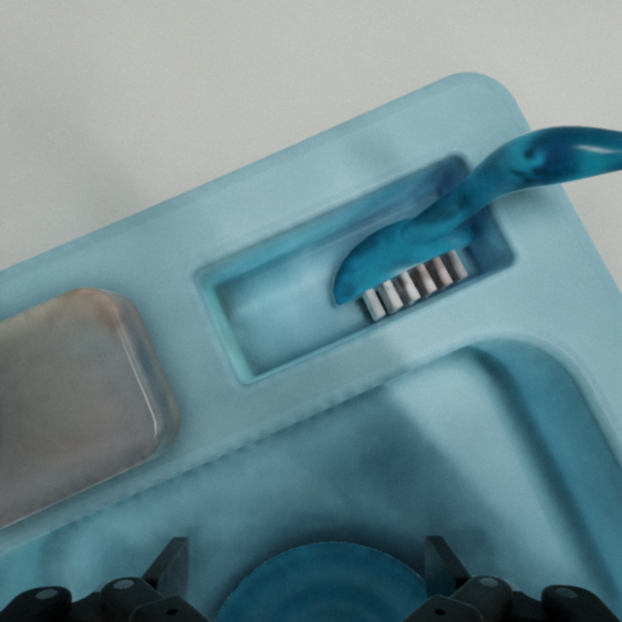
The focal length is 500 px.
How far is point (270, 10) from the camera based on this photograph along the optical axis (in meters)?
0.262

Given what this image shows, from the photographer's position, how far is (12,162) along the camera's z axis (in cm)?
25.6

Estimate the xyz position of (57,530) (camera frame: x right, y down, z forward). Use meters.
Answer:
(-0.098, 0.084, 0.192)

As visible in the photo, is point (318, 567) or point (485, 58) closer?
point (318, 567)

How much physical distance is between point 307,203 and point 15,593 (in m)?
0.166

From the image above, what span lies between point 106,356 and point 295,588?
123 mm

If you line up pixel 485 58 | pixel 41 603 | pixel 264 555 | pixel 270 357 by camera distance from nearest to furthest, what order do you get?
pixel 41 603 < pixel 270 357 < pixel 264 555 < pixel 485 58

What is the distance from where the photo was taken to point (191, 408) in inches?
5.71

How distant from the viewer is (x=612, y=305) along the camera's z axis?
0.147 metres

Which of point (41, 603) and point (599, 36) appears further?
point (599, 36)

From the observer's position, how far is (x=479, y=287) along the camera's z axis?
0.148 metres

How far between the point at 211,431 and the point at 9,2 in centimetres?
26.6

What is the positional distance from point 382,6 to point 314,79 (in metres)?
0.054

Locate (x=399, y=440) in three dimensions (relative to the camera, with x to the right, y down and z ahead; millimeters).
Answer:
(36, 52, 200)

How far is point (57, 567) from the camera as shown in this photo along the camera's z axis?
7.63 inches

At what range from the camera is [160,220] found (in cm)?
15.1

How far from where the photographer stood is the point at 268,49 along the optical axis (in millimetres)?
260

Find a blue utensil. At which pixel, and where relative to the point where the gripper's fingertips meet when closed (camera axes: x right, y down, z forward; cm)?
(546, 159), offset (5.5, -12.7, -7.7)
